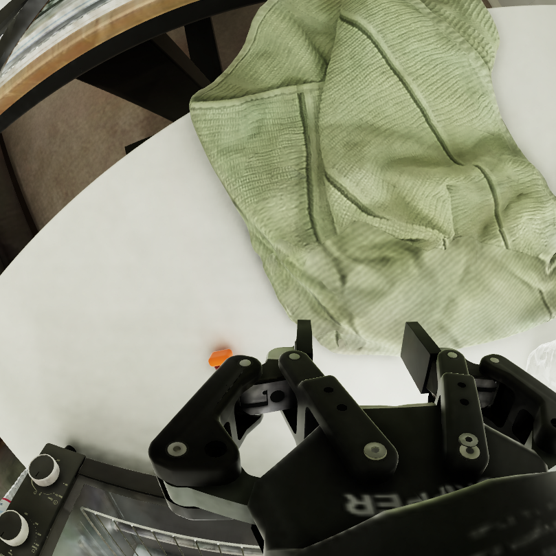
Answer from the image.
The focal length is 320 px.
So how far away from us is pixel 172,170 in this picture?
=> Around 22.6 cm
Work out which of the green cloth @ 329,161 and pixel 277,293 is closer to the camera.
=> The green cloth @ 329,161
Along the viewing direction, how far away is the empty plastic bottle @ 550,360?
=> Around 20.5 cm
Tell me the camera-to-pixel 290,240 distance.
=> Around 19.6 cm
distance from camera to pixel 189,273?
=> Around 24.7 cm
